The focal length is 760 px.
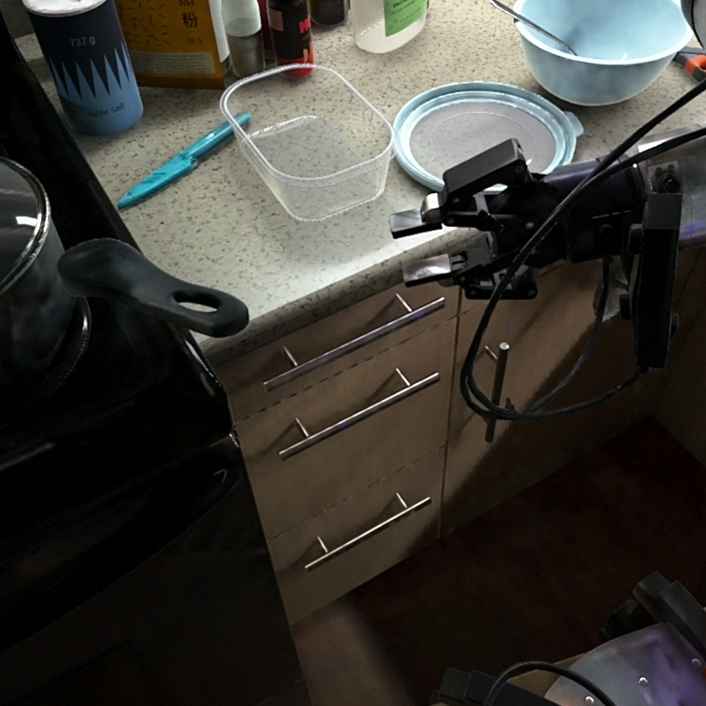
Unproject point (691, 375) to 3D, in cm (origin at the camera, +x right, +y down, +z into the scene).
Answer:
(59.1, 4.0, 132.8)

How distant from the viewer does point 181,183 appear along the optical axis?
0.78 m

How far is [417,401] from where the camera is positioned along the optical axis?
3.151 ft

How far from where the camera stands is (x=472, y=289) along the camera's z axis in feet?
1.98

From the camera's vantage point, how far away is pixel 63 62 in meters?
0.77

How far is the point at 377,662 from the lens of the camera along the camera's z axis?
1308mm

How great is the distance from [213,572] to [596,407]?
0.81 meters

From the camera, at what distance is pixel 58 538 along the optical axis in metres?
0.54

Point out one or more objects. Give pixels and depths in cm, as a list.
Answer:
- spice jar (244, 48): 86.3 cm
- drawer (318, 552): 111.2 cm
- clear rectangular container (323, 163): 78.7 cm
- pot (95, 262): 48.7 cm
- blue salt can (101, 102): 80.6 cm

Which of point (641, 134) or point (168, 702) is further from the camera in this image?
point (168, 702)

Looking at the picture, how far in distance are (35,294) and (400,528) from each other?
81.0 cm

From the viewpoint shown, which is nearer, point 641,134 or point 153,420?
point 641,134

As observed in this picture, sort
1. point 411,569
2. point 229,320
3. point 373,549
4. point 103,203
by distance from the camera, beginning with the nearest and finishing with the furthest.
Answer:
point 229,320, point 103,203, point 373,549, point 411,569

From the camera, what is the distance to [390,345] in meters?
0.85

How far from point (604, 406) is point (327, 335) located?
714 mm

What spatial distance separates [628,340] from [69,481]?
0.91m

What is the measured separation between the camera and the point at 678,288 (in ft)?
3.73

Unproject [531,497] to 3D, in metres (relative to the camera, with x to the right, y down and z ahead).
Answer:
(0.351, 0.283, 1.494)
